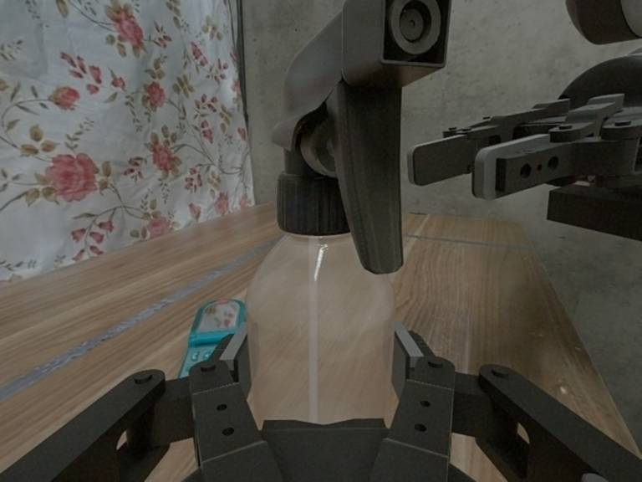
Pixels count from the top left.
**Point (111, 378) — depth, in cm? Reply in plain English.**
The camera is 29.0 cm from point (111, 378).

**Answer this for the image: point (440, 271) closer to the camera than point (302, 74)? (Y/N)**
N.

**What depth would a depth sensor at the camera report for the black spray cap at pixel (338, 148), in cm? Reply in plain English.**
The depth is 7.7 cm.

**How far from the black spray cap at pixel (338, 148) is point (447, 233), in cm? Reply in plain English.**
It's about 69.1 cm.

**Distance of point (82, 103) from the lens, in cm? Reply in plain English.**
Its depth is about 56.8 cm.

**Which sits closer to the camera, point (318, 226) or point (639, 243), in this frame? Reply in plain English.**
Point (318, 226).

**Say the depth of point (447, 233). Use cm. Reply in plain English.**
Point (447, 233) sits about 71.0 cm away.

